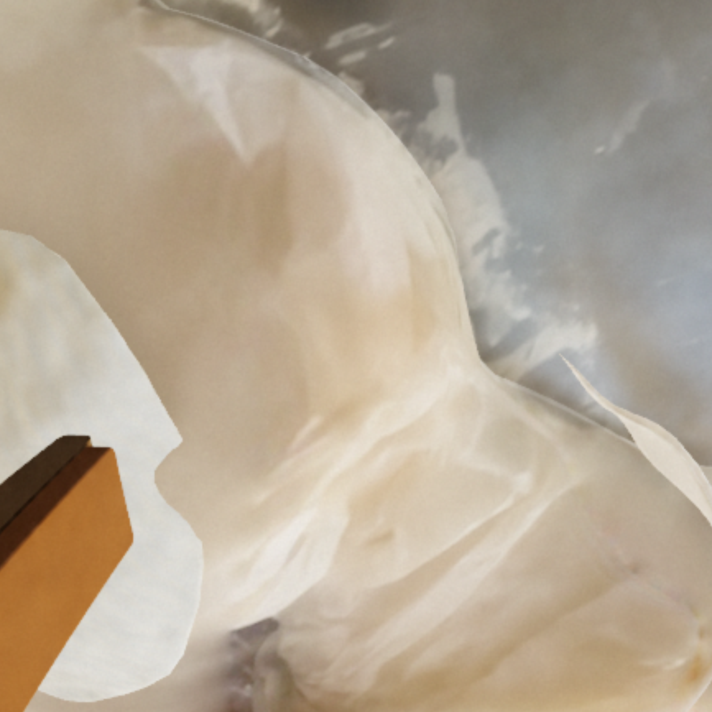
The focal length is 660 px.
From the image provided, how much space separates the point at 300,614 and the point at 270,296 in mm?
153

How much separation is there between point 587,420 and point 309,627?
0.16 meters

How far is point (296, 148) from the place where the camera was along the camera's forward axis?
0.660 ft

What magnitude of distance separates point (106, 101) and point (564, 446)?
0.22 metres

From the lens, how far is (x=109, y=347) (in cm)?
15.5

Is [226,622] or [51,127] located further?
[226,622]

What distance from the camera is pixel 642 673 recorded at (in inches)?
11.11

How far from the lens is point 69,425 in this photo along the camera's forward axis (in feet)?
0.51

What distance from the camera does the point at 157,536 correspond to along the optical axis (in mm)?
176

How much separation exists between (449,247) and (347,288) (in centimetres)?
6.6

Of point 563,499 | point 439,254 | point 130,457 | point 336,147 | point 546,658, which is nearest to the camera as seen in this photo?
point 130,457

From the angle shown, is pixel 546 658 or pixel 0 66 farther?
pixel 546 658

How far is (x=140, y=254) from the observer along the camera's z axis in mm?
176

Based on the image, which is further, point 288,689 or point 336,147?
point 288,689

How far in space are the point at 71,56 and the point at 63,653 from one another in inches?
7.69

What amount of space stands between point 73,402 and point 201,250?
0.178 feet

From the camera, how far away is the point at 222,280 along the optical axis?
0.588 ft

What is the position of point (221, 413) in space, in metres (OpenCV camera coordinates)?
(-0.036, 0.015, 0.174)

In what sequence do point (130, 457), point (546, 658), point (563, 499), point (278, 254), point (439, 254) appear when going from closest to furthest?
point (130, 457) < point (278, 254) < point (439, 254) < point (563, 499) < point (546, 658)

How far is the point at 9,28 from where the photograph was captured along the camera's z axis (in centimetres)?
18.7

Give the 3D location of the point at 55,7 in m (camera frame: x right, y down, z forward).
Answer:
(-0.104, -0.121, 0.192)

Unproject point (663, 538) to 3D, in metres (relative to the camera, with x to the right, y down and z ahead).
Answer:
(0.142, 0.083, 0.275)

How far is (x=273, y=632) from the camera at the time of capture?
0.27 meters
